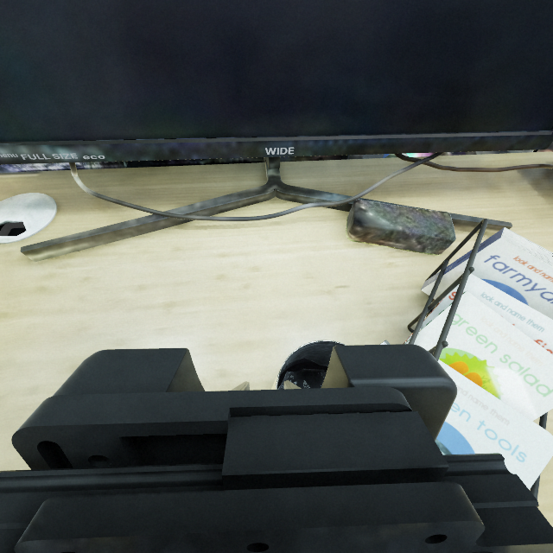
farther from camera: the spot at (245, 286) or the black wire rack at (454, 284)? the spot at (245, 286)
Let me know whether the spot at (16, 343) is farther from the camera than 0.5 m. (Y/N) N
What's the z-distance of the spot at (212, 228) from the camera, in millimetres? 333 mm
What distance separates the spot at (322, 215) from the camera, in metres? 0.351 m
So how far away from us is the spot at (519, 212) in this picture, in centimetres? 36.4 cm
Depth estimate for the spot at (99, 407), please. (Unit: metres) 0.037 m
